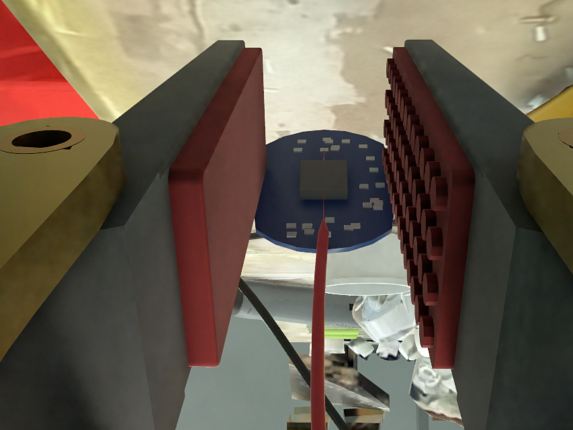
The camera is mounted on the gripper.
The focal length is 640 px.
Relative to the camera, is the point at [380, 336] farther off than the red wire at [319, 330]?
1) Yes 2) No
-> 1)
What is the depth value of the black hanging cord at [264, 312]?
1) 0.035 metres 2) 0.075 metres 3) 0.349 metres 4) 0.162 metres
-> 3)
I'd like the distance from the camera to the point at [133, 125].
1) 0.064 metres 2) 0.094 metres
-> 1)
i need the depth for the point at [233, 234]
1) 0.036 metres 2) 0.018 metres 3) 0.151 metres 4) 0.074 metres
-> 4)
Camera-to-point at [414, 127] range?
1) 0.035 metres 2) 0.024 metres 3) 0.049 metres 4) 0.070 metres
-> 4)
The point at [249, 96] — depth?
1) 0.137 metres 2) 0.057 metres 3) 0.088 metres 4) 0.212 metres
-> 3)
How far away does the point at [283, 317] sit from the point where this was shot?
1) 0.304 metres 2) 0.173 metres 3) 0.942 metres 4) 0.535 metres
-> 4)
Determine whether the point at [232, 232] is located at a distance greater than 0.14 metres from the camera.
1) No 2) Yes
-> 1)
